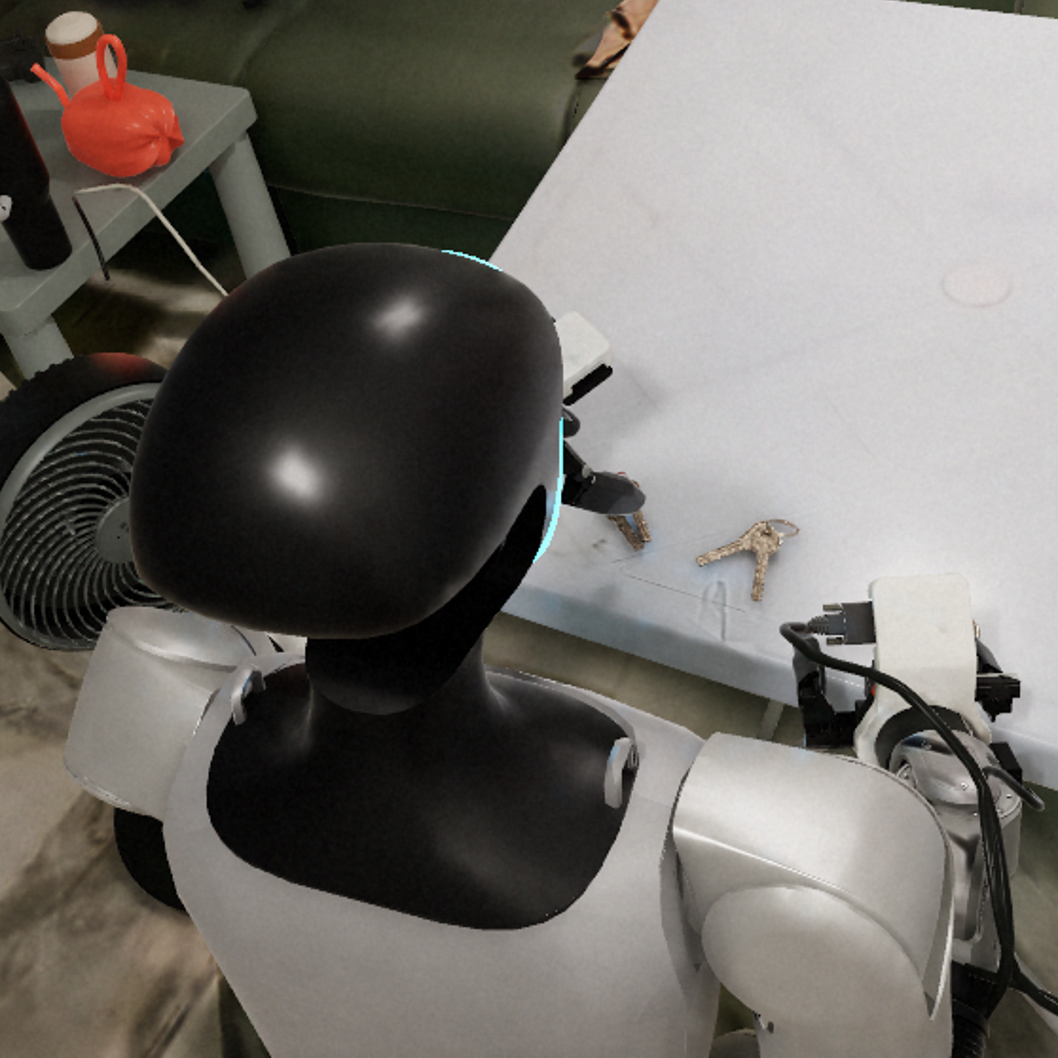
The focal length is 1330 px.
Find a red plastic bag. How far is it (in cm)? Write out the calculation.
Location: (107, 122)
Opposite edges: (62, 132), (150, 91)
Apparent span = sqrt((150 - 62)**2 + (132 - 91)**2) = 97 px
Physical span ~ 13.7 cm
Depth = focal length * physical span / apparent span = 1330 * 13.7 / 97 = 187.8 cm
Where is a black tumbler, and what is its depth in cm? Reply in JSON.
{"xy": [0, 137], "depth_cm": 164.8}
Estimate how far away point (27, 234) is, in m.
1.758
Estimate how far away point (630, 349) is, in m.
1.087
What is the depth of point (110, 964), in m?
1.637
